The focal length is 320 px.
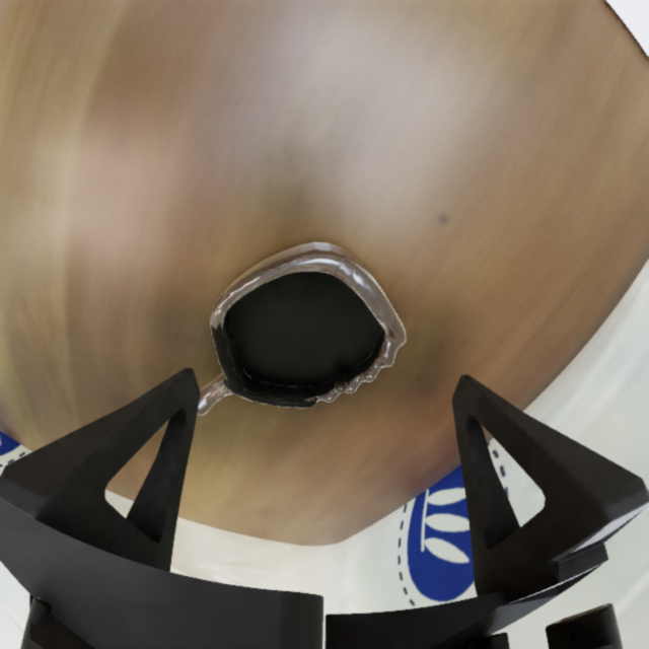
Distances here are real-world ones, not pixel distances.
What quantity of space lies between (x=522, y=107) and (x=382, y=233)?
78 mm

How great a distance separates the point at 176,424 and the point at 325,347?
0.066 meters

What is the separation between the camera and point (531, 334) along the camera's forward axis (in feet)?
0.476

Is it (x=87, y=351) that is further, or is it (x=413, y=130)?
(x=87, y=351)

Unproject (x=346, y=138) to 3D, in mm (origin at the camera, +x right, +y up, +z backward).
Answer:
(7, 64, -97)

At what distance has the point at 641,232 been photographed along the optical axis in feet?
0.356

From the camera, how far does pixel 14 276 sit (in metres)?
0.119

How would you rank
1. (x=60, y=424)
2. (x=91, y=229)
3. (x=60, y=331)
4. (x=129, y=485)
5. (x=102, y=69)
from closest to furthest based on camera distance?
1. (x=102, y=69)
2. (x=91, y=229)
3. (x=60, y=331)
4. (x=60, y=424)
5. (x=129, y=485)

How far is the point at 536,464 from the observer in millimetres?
61

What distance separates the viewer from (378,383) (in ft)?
0.528

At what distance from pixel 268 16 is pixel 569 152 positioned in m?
0.128

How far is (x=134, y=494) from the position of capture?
0.835 ft

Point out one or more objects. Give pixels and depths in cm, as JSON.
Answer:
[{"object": "dish", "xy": [275, 330], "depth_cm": 12.7}]

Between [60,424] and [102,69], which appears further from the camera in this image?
[60,424]

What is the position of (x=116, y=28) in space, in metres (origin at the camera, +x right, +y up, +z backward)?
(-0.078, 0.111, -0.063)

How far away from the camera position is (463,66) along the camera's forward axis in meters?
0.079

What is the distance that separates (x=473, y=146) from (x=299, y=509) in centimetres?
28.8

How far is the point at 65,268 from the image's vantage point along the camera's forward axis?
0.390 ft
